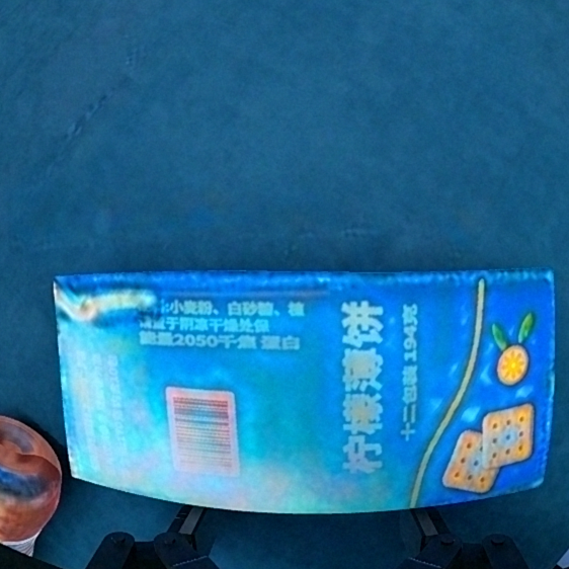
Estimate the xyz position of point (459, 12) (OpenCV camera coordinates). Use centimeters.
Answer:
(10.4, -16.3, 17.7)

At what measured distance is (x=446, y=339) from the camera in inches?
5.50

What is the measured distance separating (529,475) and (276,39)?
0.25 metres

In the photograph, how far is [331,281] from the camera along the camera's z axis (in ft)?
0.47

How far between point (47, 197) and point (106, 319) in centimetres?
9.7

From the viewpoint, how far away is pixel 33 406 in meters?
0.19

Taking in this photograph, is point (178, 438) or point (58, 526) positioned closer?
point (178, 438)

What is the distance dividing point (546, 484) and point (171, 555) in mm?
195

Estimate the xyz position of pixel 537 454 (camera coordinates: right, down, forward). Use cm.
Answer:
(10.7, 7.7, 13.4)

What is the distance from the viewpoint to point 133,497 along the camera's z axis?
0.602 ft

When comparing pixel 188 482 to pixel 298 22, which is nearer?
pixel 188 482

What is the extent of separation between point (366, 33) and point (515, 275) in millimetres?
151

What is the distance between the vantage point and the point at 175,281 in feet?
0.49

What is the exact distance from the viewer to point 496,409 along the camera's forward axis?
13.7 cm

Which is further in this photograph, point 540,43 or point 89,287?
point 540,43

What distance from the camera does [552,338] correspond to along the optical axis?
0.14 meters

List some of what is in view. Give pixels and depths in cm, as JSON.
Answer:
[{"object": "blue box", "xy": [238, 432], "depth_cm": 14.5}]

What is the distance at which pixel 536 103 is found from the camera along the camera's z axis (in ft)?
0.57
